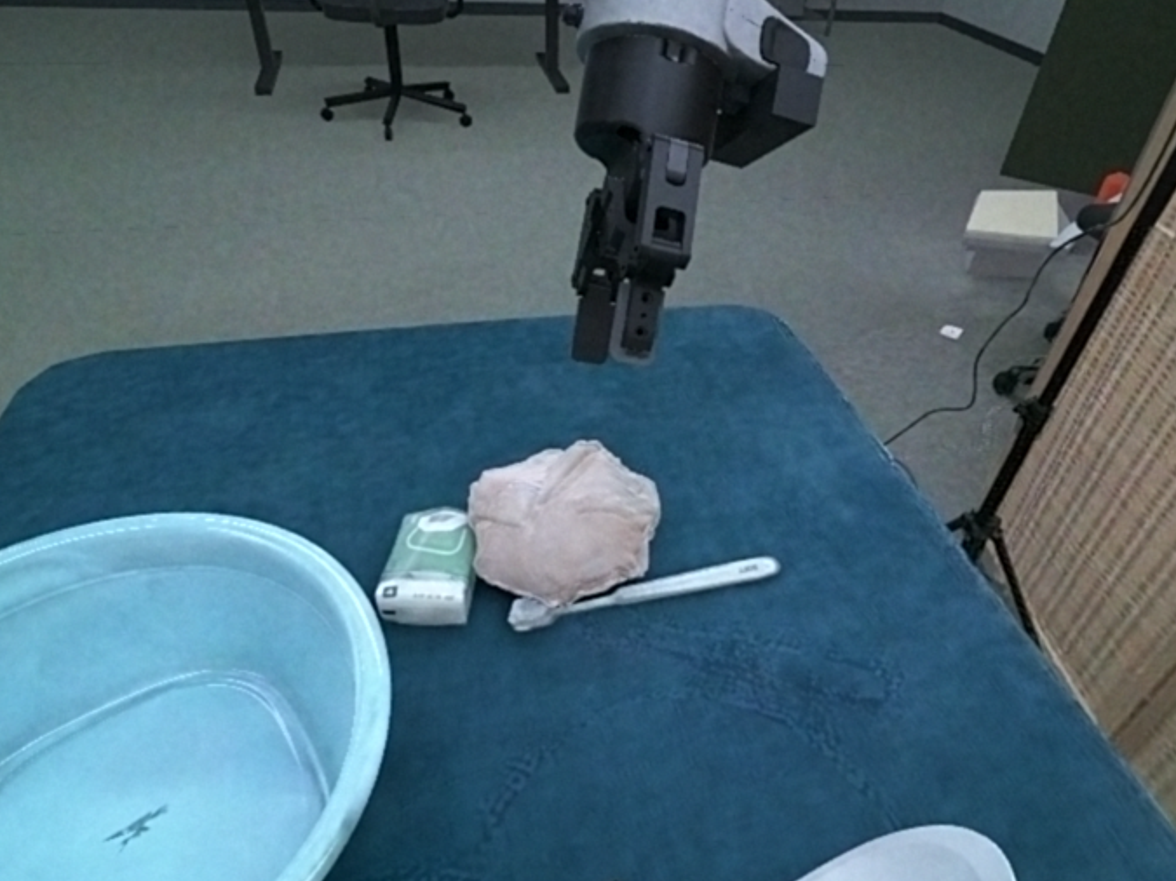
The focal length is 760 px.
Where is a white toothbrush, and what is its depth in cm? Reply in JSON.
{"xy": [525, 613], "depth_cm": 47.1}
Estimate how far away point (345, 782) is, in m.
0.308
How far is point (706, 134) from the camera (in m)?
0.391
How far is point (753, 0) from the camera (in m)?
0.383
